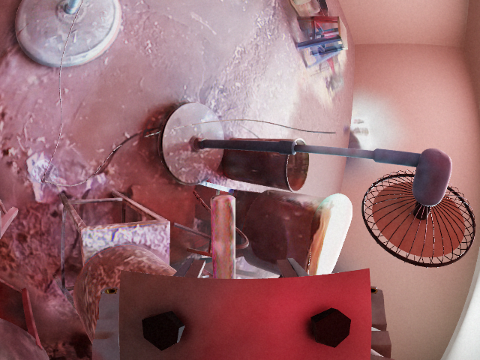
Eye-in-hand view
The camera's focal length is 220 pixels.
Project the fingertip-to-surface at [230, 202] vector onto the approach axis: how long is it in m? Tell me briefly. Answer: 0.019 metres ahead.
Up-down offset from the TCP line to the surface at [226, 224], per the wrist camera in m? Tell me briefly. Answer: 0.031 metres up.
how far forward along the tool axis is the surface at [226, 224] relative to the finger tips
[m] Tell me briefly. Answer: Looks like 0.019 metres.
